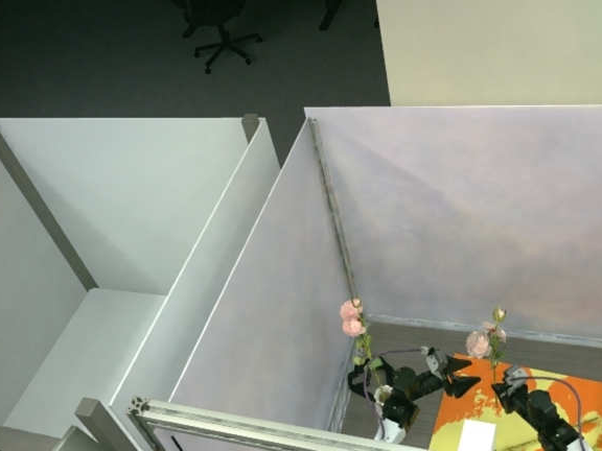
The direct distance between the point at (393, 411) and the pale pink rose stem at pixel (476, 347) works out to 0.3 metres.
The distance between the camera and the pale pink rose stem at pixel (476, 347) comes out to 1.7 metres.
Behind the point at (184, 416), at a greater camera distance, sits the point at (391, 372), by 1.1 metres.
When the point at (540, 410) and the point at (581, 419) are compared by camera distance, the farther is the point at (581, 419).
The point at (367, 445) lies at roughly 1.1 metres from the camera.
